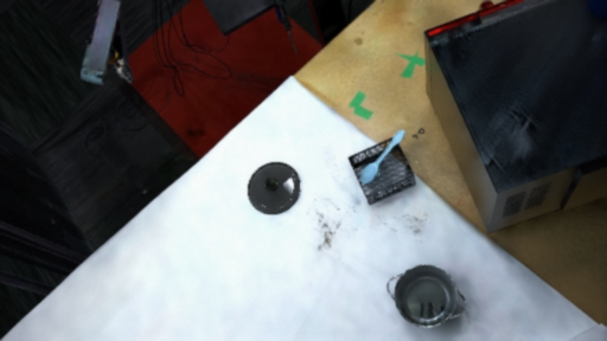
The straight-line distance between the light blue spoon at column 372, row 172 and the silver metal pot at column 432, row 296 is 1 foot.
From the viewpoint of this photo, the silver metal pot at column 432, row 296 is 4 feet away.
